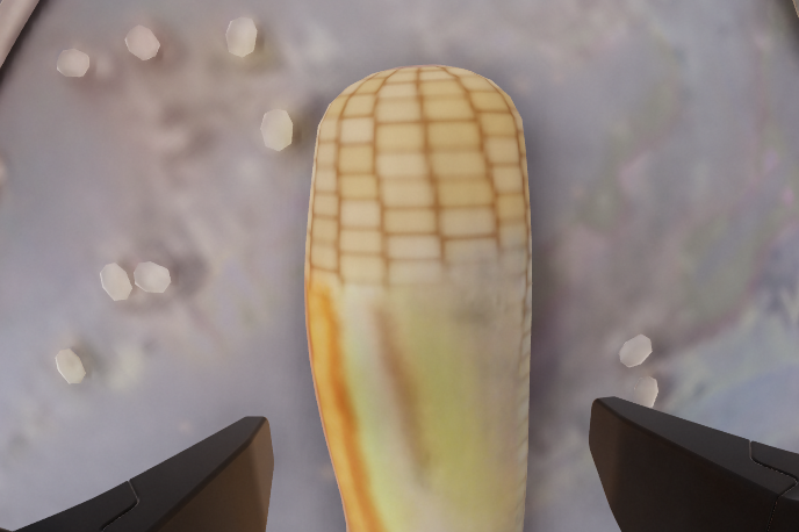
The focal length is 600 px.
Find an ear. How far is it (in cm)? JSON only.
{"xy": [440, 394], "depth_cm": 10.3}
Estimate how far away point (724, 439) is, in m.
0.073
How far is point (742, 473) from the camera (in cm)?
6.1
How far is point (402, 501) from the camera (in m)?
0.108
